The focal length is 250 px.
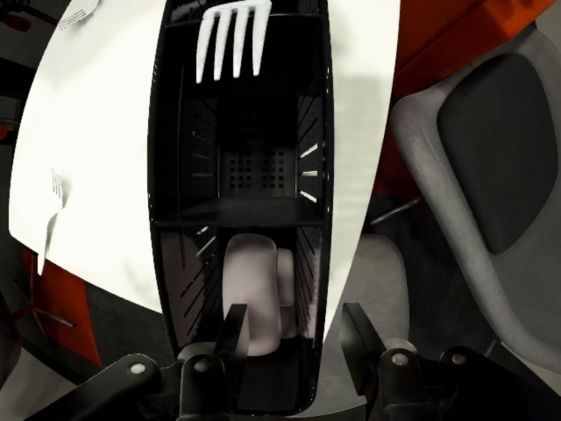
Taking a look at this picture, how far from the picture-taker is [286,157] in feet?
0.55

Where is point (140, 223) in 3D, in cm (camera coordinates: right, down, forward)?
(-12.1, 1.1, 19.2)

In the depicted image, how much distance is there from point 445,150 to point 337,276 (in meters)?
0.38

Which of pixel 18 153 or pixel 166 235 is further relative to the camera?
pixel 18 153

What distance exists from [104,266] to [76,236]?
47 mm

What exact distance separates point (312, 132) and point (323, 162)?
2.7 cm

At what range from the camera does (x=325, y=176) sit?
0.07 meters

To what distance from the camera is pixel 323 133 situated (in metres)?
0.07

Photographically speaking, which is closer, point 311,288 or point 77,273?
point 311,288

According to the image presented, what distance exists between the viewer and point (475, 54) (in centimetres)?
29.2

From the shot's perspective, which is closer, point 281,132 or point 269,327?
point 269,327

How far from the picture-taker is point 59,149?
18.3cm

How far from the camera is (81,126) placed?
18.0 centimetres

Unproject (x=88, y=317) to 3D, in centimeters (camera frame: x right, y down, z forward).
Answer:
(-101.7, 56.7, 95.1)

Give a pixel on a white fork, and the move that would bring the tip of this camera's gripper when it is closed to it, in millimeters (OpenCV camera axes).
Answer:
(262,16), offset (-12, -112, -41)

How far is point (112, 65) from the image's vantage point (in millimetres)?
172

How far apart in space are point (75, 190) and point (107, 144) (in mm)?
62

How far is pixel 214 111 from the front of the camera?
147mm

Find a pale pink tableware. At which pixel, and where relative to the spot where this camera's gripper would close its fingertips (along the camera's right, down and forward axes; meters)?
[249, 274], offset (-0.020, -0.021, 0.002)
